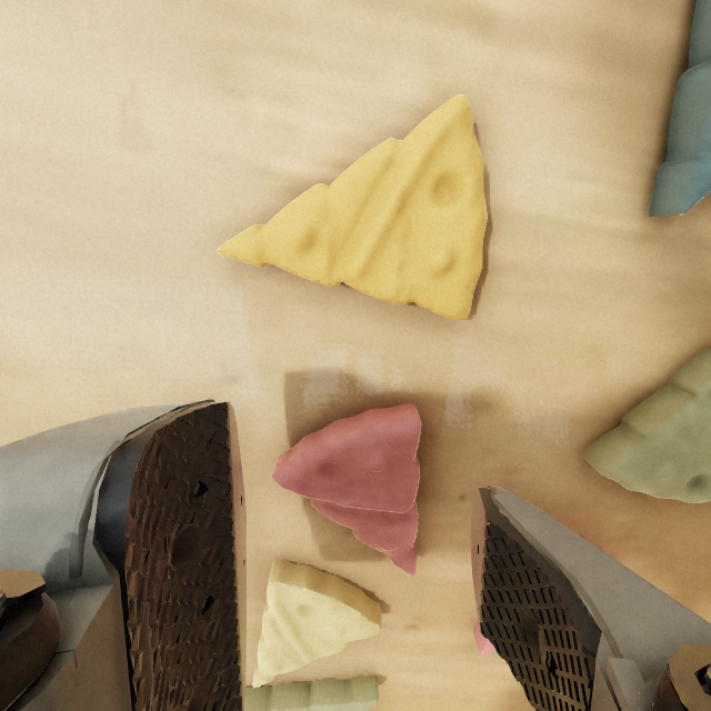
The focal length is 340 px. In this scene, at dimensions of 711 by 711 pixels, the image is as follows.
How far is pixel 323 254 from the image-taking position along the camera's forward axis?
0.204 feet

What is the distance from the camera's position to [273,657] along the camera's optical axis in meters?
0.103

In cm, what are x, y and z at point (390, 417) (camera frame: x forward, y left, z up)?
(7.8, -0.8, -1.4)

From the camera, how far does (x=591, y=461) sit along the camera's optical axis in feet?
0.277

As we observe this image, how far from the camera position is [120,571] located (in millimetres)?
31

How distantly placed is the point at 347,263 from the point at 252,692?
0.504 feet

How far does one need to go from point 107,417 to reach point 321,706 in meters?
0.134

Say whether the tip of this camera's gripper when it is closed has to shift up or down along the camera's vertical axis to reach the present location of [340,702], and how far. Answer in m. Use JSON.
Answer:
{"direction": "down", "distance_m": 0.083}

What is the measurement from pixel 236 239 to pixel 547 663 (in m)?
0.079

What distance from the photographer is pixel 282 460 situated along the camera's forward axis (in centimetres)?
8.3

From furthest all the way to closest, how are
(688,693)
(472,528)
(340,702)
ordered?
(340,702) > (472,528) > (688,693)

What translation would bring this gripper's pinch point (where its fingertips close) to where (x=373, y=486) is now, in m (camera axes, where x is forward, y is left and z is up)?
(0.004, -0.004, 0.004)

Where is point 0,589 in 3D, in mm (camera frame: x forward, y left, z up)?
(23, 24, -16)

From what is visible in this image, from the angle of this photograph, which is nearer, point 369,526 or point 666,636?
point 666,636

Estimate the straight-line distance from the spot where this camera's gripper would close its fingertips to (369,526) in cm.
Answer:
1.3

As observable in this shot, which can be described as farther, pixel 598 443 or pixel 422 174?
pixel 598 443

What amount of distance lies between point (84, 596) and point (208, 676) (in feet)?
0.117

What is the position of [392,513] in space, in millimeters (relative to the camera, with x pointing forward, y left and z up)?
(85, -9, -40)

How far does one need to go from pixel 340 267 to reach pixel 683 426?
8.4 cm

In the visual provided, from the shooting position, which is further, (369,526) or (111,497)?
(369,526)

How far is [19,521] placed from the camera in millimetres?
30

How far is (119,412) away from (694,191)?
0.099 metres

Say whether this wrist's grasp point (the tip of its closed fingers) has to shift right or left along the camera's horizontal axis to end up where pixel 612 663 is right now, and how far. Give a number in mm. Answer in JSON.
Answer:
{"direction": "right", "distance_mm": 22}

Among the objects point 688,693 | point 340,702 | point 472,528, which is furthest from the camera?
point 340,702

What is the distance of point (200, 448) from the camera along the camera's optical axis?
1.87 inches

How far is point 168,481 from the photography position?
1.63 inches

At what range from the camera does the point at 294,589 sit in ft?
0.311
